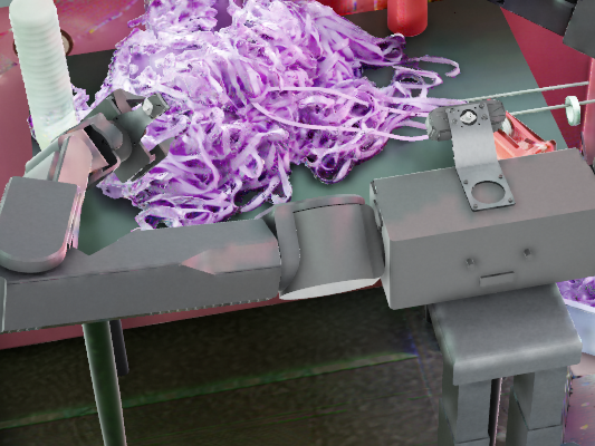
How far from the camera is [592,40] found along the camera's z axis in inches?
81.73

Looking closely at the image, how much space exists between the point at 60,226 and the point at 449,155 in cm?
78.8

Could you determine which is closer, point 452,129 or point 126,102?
point 452,129

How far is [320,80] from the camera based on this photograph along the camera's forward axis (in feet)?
7.623

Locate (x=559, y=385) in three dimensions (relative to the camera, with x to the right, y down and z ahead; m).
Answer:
(0.318, 0.197, 1.785)

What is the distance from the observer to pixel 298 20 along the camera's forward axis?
7.692 ft

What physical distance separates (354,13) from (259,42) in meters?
0.286

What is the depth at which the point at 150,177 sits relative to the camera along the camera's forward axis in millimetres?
2147

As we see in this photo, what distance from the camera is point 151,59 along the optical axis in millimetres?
2323

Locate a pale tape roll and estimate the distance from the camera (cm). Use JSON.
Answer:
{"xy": [574, 117], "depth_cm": 227.9}

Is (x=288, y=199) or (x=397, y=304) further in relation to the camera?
(x=288, y=199)

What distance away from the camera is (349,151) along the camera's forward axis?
7.240 ft

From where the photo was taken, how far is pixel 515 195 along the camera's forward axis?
1734mm

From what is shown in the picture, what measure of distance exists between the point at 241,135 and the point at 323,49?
242 mm

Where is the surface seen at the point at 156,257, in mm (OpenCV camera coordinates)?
(-155, 38, 1628)

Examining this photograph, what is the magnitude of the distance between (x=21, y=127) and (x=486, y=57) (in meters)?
0.808

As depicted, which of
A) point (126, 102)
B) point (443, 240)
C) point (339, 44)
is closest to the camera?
point (443, 240)

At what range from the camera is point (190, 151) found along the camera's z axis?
2.179 metres
